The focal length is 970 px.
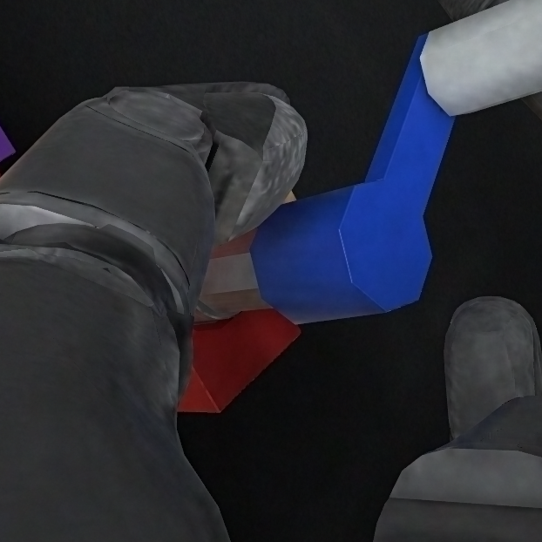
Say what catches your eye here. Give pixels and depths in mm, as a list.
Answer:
- crank [351, 261]: 136 mm

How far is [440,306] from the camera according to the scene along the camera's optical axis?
420 mm

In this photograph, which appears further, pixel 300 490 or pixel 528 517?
pixel 300 490

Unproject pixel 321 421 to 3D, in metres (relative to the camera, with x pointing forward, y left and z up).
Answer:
(0.370, -0.019, -0.057)

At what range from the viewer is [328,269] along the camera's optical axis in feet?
0.45

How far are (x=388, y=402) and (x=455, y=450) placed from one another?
1.082 feet

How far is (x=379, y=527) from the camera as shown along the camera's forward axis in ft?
0.22

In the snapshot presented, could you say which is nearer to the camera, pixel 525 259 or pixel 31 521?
pixel 31 521

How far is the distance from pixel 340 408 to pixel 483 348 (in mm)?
234

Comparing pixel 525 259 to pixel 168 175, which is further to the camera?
pixel 525 259

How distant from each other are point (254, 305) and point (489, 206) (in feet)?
1.01

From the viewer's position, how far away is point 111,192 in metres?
0.09

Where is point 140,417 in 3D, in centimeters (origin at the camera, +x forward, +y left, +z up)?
(6.2, 0.8, -0.9)

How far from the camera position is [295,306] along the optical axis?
14.8 centimetres

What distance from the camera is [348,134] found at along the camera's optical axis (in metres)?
0.39

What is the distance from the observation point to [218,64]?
0.35 metres

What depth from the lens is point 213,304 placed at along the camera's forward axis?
16.8 cm

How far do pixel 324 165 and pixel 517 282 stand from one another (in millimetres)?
130
